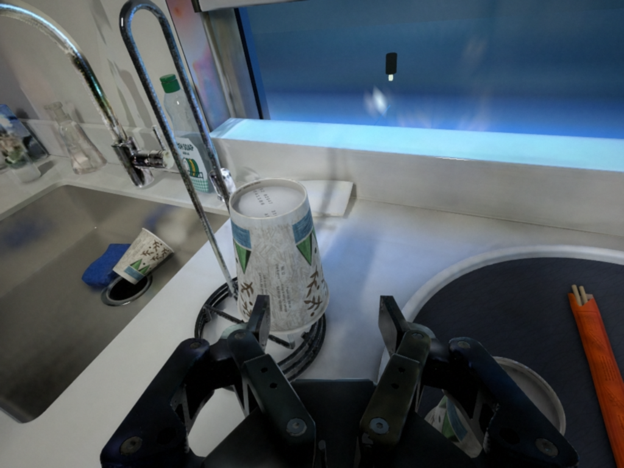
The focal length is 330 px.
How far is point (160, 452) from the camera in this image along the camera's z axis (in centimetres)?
9.5

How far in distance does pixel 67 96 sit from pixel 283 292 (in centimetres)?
88.8

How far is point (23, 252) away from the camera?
80.3 centimetres

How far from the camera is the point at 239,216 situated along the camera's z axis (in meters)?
0.229

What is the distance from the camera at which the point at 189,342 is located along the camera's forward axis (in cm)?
14.3

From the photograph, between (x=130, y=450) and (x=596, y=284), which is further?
(x=596, y=284)

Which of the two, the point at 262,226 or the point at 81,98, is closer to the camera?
the point at 262,226

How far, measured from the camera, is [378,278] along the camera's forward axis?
462mm

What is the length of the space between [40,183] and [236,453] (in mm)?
1029

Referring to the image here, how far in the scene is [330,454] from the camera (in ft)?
0.318

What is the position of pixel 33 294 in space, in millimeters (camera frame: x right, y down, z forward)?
(-662, 143, 775)

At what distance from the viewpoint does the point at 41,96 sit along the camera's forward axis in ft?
2.796

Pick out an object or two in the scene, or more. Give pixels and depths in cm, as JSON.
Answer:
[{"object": "red wrapped chopsticks", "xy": [591, 336], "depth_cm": 33.5}, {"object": "tap spout", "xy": [36, 21], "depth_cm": 51.7}, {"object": "coffee cup", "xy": [141, 248], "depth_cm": 74.9}, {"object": "clear bottle", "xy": [82, 156], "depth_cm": 82.6}, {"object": "wire holder", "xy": [142, 72], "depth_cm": 21.1}]

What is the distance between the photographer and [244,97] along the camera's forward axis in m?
0.724

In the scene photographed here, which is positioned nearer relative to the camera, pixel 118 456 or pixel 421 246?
pixel 118 456

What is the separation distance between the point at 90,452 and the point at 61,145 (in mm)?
900

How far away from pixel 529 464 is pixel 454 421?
13.8 cm

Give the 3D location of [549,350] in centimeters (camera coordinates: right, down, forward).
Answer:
(24.5, 12.0, 33.6)
